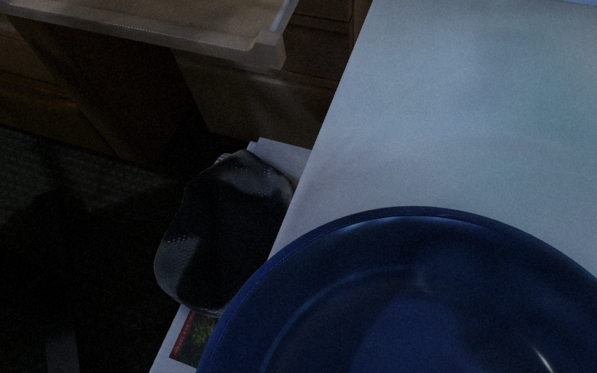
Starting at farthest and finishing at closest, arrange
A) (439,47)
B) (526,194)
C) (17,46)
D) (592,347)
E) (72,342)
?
(72,342), (17,46), (439,47), (526,194), (592,347)

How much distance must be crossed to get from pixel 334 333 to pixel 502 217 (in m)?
0.125

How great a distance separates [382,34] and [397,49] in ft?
0.063

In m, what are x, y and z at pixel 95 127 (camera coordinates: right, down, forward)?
(-0.473, -0.138, 1.053)

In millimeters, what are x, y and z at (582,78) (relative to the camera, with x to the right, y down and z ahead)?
(199, -76, 316)

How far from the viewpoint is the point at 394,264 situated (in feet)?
0.777

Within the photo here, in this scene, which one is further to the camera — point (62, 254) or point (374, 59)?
point (62, 254)

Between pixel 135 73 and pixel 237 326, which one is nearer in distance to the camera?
pixel 237 326

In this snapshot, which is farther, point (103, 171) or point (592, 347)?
point (103, 171)

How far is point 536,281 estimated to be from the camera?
0.688 feet

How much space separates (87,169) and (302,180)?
1.155 meters

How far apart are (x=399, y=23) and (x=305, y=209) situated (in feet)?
0.585

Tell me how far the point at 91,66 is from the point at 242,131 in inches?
15.14

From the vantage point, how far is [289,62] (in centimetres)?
84.6

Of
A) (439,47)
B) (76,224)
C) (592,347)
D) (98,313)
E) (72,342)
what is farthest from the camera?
(76,224)

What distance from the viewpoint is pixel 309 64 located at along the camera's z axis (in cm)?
83.3

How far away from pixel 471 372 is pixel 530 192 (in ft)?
0.394

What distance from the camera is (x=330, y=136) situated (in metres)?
0.313

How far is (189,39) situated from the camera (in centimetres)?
48.5

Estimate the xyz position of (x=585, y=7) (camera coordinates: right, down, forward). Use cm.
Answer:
(22.1, -13.8, 34.8)

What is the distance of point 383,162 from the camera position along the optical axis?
0.980ft

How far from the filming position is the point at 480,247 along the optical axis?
0.217m

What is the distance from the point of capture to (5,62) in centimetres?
96.5
